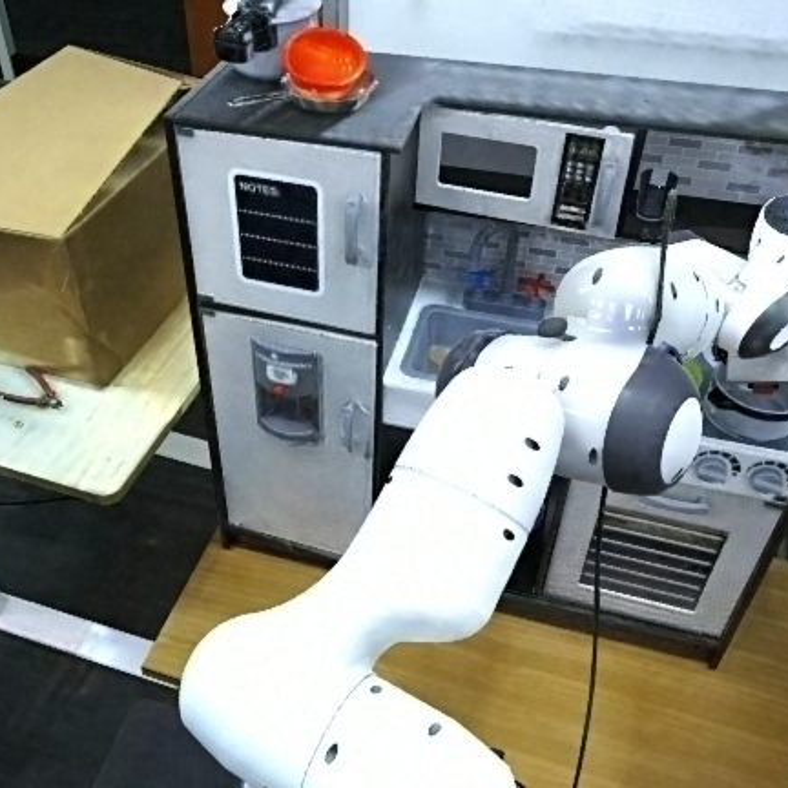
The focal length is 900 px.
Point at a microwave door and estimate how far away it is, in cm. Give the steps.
Pixel: (467, 150)
Edge pixels: (417, 155), (623, 186)
Size in the image = √((623 - 417)² + (186 - 155)²) = 208 px
Physical size ≈ 27.7 cm
Depth = focal length · physical size / size in the image = 900 · 27.7 / 208 = 119.9 cm
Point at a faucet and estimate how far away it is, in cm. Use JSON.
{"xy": [484, 238], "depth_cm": 132.5}
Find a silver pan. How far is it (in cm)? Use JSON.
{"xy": [352, 103], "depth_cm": 115.8}
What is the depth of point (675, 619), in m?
1.500
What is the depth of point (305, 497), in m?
1.578
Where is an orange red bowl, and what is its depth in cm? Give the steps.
Pixel: (340, 64)
Edge pixels: (295, 33), (350, 88)
Size in the image = √((350 - 295)² + (88 - 33)²) = 78 px
Physical size ≈ 10.6 cm
Depth = focal length · physical size / size in the image = 900 · 10.6 / 78 = 122.3 cm
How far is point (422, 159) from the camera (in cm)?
126.2
